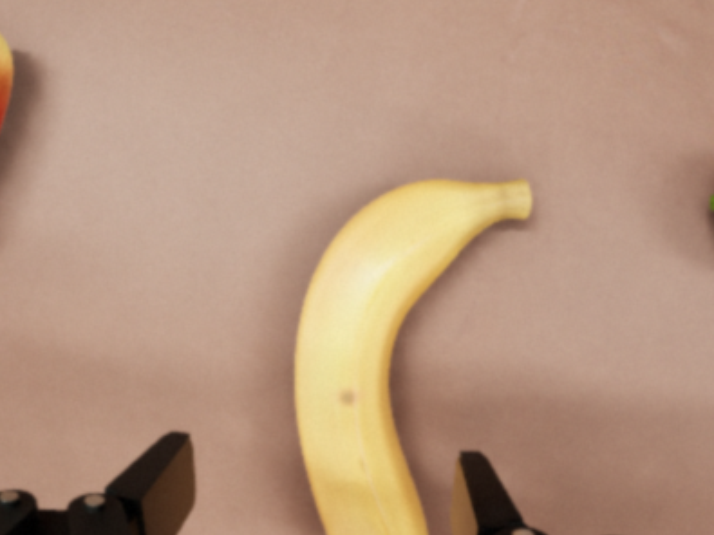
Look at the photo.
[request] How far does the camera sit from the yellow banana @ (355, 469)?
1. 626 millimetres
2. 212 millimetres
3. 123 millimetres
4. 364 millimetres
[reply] 2
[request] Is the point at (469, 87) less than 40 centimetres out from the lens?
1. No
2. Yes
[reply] 2
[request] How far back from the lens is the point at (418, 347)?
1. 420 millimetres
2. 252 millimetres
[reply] 2
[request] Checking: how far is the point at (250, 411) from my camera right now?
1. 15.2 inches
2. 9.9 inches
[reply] 2
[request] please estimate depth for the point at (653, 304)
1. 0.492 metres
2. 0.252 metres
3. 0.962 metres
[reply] 2
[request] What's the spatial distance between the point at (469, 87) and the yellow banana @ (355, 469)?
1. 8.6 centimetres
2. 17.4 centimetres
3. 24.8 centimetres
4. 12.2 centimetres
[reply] 2
